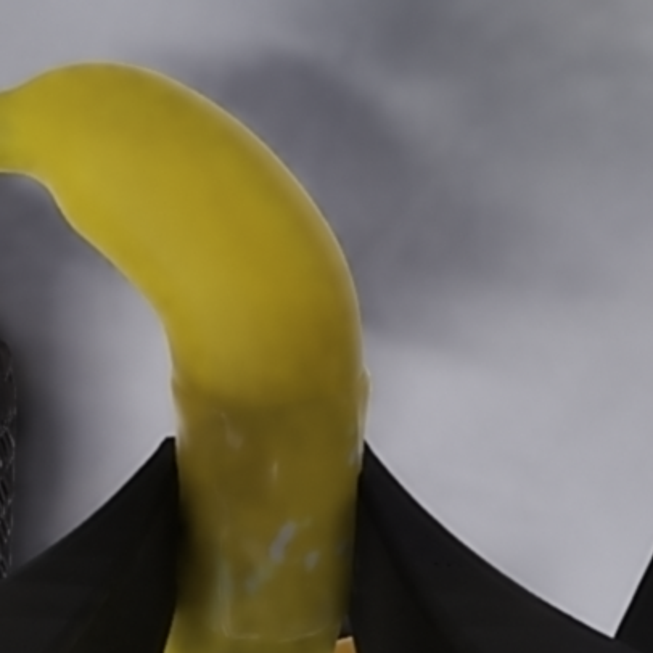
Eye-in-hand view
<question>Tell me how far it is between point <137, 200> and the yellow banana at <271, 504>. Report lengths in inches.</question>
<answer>2.0</answer>
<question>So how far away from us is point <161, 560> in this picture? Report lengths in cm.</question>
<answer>8.8</answer>
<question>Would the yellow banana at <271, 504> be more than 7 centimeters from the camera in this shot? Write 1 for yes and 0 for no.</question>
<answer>1</answer>
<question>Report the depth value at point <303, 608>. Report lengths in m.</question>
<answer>0.091</answer>
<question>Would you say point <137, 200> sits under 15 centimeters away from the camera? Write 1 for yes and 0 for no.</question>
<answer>1</answer>
